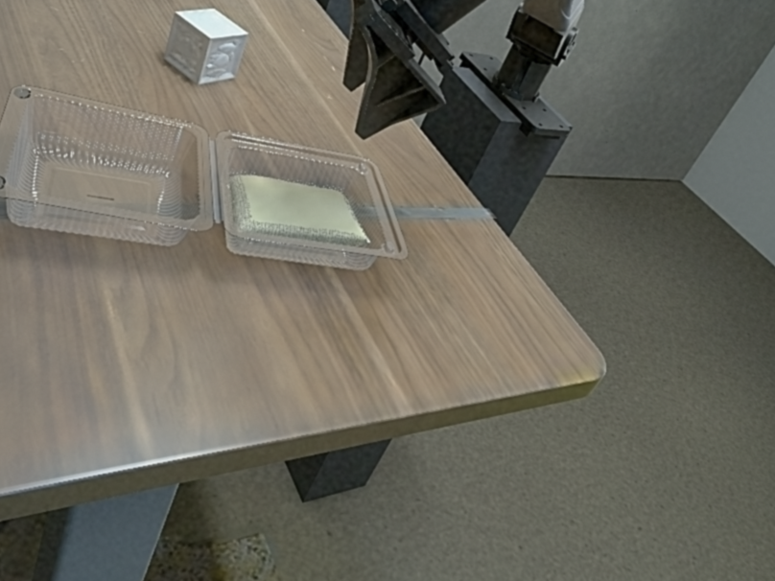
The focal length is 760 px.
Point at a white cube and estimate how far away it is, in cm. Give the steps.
Pixel: (213, 39)
Edge pixels: (168, 36), (241, 57)
Size in pixels = √((241 - 168)² + (57 - 36)²) = 76 px
Actual size ≈ 7.3 cm
Distance = focal length × actual size / size in pixels = 760 × 7.3 / 76 = 73.0 cm
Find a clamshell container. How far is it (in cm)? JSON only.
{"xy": [150, 149], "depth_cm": 61.9}
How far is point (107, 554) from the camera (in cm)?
51.0
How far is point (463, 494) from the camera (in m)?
1.603
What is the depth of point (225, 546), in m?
1.312
